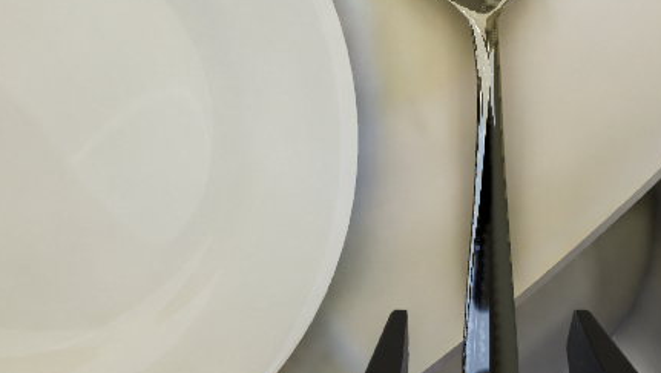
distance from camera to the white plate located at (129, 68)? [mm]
169
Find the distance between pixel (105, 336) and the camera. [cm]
18.4
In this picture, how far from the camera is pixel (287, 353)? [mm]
160
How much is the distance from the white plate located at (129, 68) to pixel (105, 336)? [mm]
79
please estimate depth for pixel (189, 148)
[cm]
17.1
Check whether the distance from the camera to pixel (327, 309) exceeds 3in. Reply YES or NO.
YES
